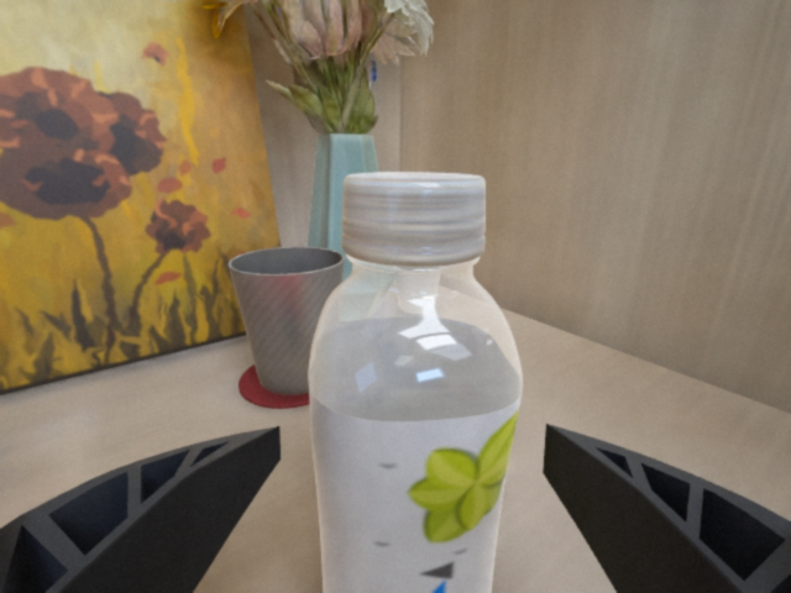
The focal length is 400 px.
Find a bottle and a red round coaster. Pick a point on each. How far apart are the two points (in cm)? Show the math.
Bottle: pixel (431, 492), depth ≈ 10.7 cm
Red round coaster: pixel (257, 393), depth ≈ 32.3 cm
Gap in the image plane ≈ 12.4 cm
Depth gap = 32.3 - 10.7 = 21.6 cm
Straight-line distance = sqrt(gap in the image plane^2 + depth gap^2) = sqrt(12.4^2 + 21.6^2) = 24.9 cm
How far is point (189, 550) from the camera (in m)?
0.083
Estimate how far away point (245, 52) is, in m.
0.401
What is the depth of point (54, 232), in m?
0.329
